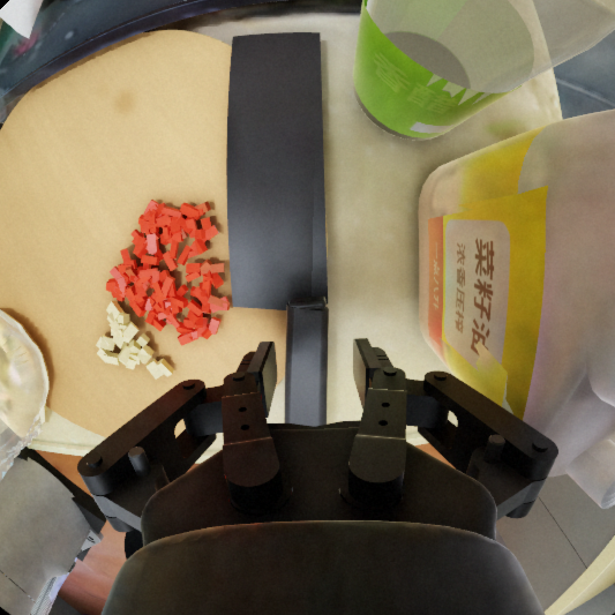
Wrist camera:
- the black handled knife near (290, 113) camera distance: 162 millimeters
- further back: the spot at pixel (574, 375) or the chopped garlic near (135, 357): The chopped garlic near (135, 357)
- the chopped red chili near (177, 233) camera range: 174 millimeters
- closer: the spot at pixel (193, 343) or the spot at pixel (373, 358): The spot at pixel (373, 358)
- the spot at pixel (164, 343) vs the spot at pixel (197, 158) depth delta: 30 millimeters
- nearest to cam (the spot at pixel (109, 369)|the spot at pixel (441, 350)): The spot at pixel (441, 350)
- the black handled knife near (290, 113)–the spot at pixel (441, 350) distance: 162 millimeters
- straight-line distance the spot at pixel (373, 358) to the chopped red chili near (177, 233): 131 millimeters
